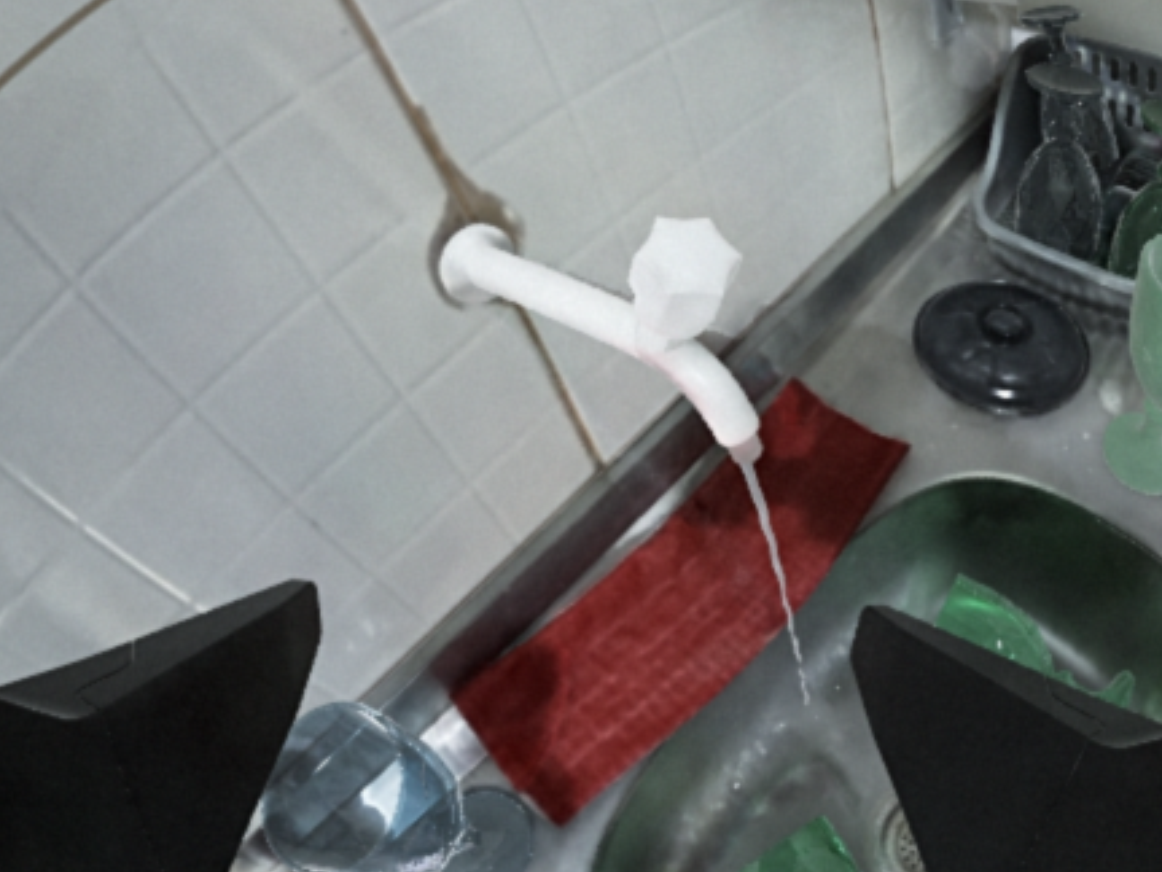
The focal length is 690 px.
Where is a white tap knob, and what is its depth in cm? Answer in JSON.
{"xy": [679, 281], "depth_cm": 17.3}
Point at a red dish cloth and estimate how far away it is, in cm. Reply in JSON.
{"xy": [633, 644], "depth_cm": 41.5}
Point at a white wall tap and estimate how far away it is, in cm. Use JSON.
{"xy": [611, 318], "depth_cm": 22.9}
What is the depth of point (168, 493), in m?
0.262
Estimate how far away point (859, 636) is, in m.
0.103
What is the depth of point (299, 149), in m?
0.224
